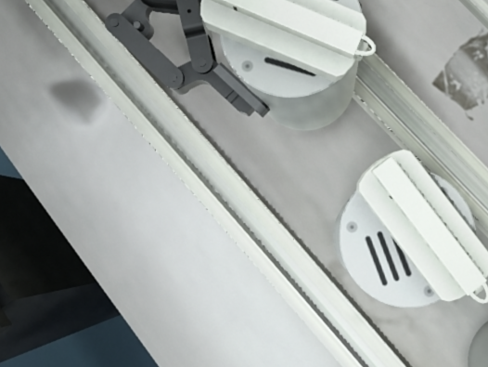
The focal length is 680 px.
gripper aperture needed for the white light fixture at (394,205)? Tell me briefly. It measures about 77 millimetres.
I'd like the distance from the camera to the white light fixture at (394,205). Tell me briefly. I'd estimate 349 millimetres.
